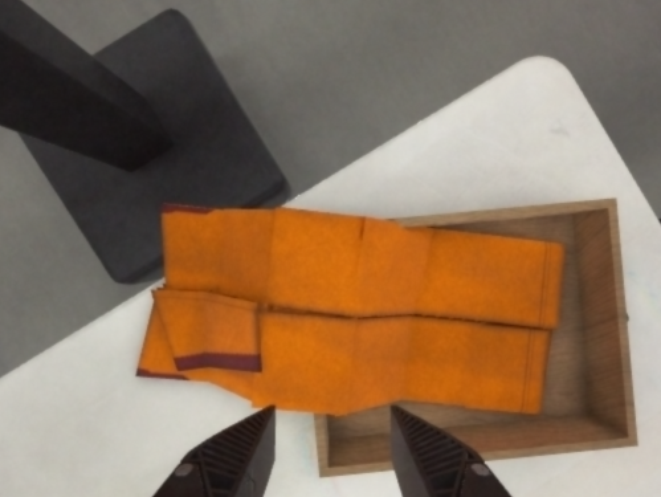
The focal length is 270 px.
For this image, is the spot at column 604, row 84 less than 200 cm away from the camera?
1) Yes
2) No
1
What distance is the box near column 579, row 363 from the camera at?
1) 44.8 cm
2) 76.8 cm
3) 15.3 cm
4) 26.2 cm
4
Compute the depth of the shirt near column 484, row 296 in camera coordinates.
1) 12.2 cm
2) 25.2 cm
2
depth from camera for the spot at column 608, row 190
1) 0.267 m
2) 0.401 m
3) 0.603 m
1
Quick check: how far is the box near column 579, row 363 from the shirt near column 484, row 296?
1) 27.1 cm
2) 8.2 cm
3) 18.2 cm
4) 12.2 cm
4
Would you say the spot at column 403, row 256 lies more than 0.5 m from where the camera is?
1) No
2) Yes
1
